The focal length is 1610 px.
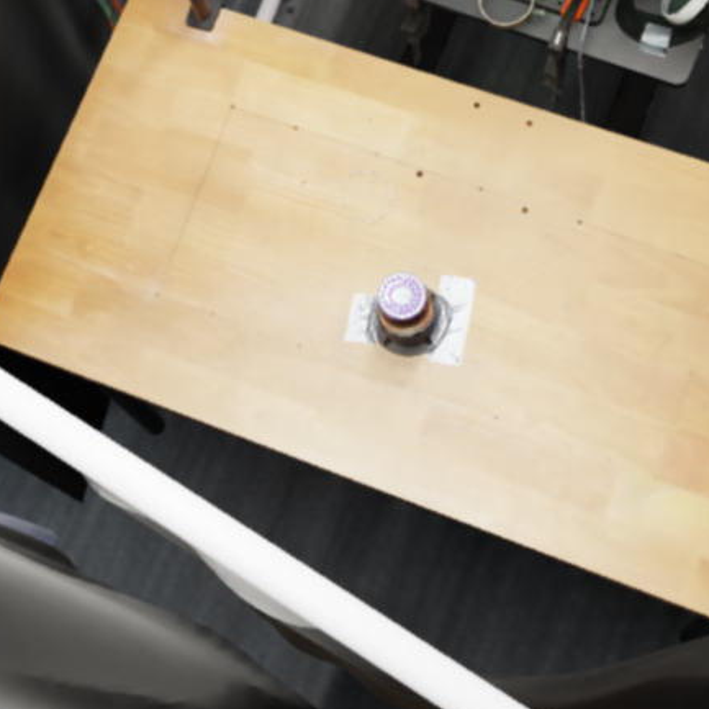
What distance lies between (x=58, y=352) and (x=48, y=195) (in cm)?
24.2

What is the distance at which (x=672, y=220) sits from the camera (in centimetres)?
226.2

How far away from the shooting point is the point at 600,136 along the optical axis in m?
2.301

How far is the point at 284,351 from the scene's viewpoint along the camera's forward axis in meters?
2.270

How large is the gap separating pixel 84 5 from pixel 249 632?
1192 millimetres

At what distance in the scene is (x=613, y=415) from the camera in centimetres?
220.5

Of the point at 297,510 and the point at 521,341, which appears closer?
the point at 521,341

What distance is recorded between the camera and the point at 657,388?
2.208 m

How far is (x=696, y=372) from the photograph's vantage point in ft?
7.245

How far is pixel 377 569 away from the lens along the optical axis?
3046 millimetres

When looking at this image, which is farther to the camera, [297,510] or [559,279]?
[297,510]

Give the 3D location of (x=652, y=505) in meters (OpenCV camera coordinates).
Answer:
(0.394, 0.199, 2.172)

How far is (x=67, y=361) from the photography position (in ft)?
7.535

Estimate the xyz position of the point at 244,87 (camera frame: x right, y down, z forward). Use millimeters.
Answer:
(-162, -396, 2372)

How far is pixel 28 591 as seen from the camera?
1.333 m

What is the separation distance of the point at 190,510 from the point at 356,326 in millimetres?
1333

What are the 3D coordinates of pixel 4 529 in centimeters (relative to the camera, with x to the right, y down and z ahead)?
(-59.7, 29.9, 273.7)

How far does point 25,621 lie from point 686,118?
225.7 cm

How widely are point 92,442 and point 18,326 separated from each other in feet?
4.585

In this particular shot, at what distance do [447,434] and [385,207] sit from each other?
1.121 feet
